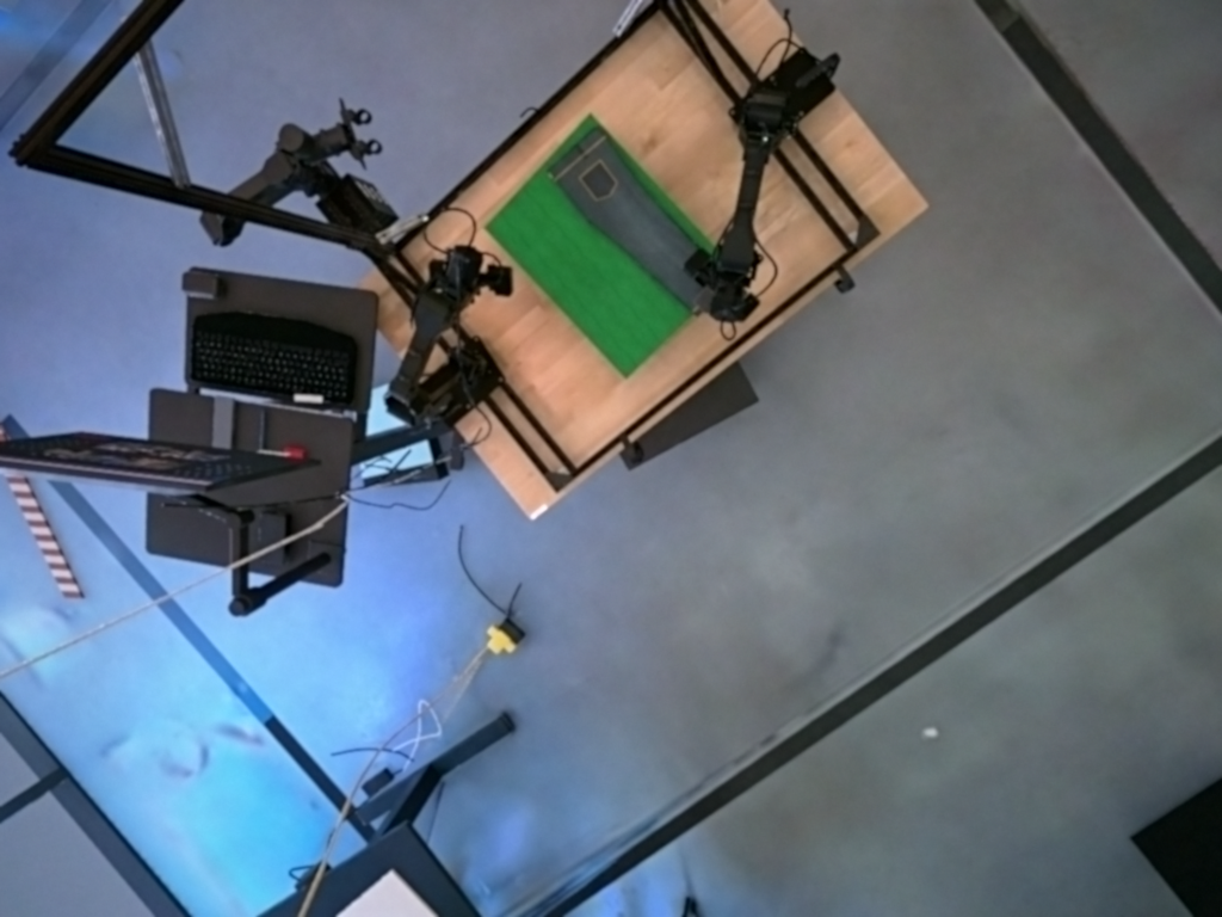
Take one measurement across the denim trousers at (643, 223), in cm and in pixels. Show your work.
Real size ≈ 13.2 cm
Edges: (617, 245), (662, 208)
Size in pixels = sqrt((662 - 617)^2 + (245 - 208)^2) = 58 px
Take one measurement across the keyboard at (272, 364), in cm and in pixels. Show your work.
Real size ≈ 19.8 cm
Edges: (268, 392), (279, 316)
Size in pixels = sqrt((279 - 268)^2 + (392 - 316)^2) = 77 px
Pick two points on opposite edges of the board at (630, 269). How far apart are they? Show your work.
Real size ≈ 49.3 cm
Edges: (537, 170), (682, 325)
Size in pixels = sqrt((682 - 537)^2 + (325 - 170)^2) = 212 px
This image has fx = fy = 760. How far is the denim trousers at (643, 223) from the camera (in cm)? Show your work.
Distance = focal length * real size / size in pixels = 760 * 13.2 / 58 = 173.0 cm
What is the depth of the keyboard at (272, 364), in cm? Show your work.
Distance = focal length * real size / size in pixels = 760 * 19.8 / 77 = 195.4 cm
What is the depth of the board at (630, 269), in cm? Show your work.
Distance = focal length * real size / size in pixels = 760 * 49.3 / 212 = 176.7 cm
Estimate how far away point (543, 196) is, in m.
1.776
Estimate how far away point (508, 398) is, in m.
1.940
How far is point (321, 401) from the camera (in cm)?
194.9
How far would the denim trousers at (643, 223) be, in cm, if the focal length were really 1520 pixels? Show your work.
Distance = focal length * real size / size in pixels = 1520 * 13.2 / 58 = 345.9 cm
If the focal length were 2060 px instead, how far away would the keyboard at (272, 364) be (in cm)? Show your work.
Distance = focal length * real size / size in pixels = 2060 * 19.8 / 77 = 529.7 cm
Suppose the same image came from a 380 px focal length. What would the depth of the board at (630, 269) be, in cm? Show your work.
Distance = focal length * real size / size in pixels = 380 * 49.3 / 212 = 88.4 cm
